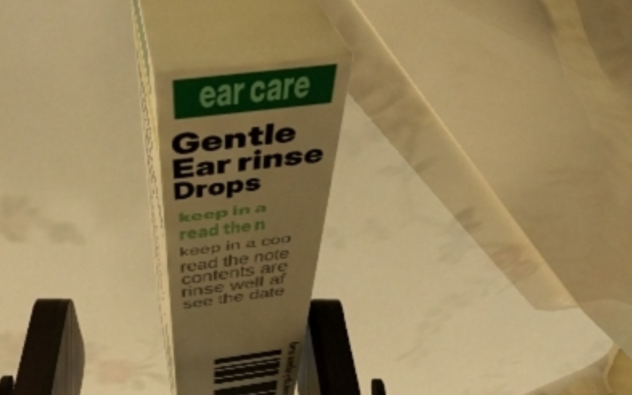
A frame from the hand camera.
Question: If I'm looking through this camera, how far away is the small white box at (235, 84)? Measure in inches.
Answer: I'd say 2.8 inches.

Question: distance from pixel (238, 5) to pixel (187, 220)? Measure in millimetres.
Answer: roughly 29 millimetres

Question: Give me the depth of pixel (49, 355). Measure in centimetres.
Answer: Its depth is about 10.4 centimetres.

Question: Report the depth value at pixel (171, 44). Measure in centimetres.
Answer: Estimated at 7.3 centimetres.

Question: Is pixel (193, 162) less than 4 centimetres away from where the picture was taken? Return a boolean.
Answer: false

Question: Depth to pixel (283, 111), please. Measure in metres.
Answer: Pixel (283, 111) sits about 0.077 metres away.

